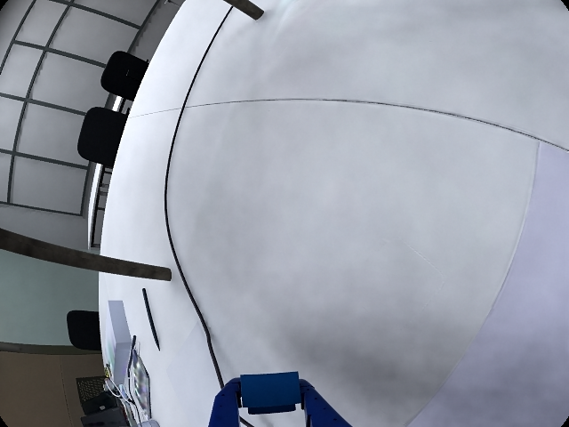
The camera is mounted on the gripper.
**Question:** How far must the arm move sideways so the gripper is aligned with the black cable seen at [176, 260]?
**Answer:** Left: 154 millimetres.

